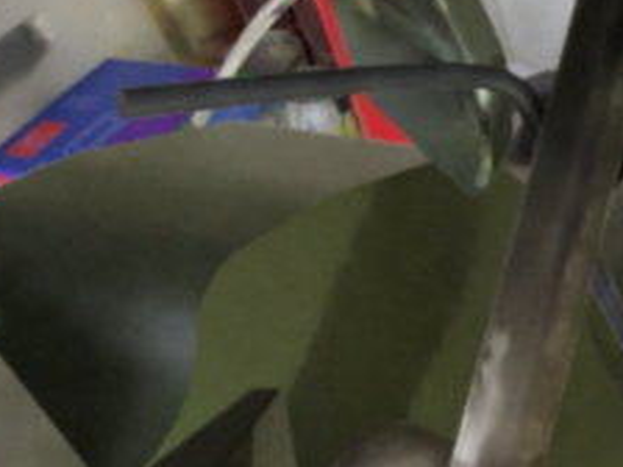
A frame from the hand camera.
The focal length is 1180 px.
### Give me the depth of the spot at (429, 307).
27.6cm

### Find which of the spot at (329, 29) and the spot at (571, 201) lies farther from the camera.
The spot at (329, 29)

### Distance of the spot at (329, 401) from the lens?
25.0cm

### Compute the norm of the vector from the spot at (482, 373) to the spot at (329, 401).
4.8cm

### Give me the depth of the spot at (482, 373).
21.1cm

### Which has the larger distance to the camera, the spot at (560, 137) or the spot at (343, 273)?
The spot at (343, 273)

